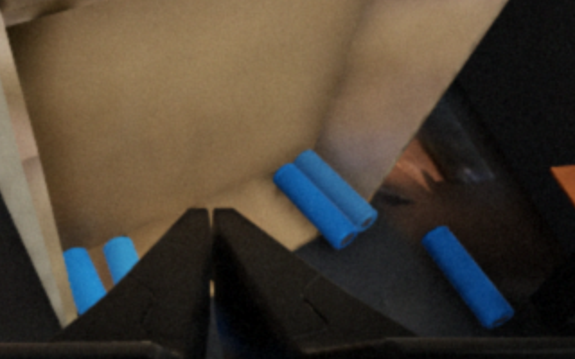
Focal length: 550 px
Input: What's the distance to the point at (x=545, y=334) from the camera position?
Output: 26.6 cm
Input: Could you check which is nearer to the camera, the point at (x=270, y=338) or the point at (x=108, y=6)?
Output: The point at (x=270, y=338)
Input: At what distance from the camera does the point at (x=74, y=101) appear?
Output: 17.9 cm
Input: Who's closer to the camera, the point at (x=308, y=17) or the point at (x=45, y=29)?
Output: The point at (x=45, y=29)
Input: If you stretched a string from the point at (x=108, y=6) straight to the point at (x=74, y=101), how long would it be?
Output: 3.6 cm
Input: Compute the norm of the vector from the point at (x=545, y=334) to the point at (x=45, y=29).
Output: 24.4 cm
